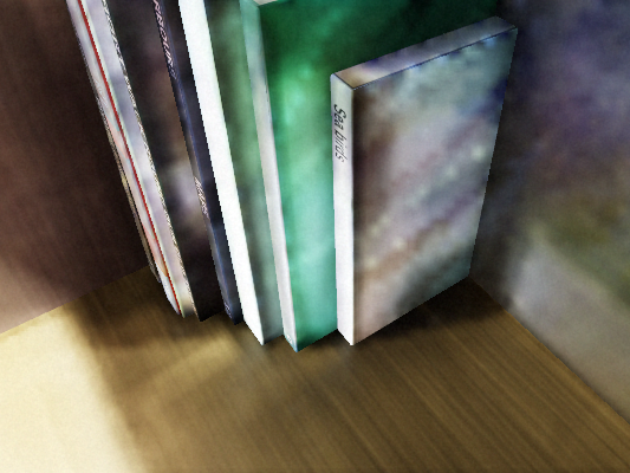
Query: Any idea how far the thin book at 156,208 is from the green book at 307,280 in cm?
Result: I get 10cm.
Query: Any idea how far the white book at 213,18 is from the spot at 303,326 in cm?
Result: I get 20cm.
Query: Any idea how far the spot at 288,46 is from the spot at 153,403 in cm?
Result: I get 23cm.
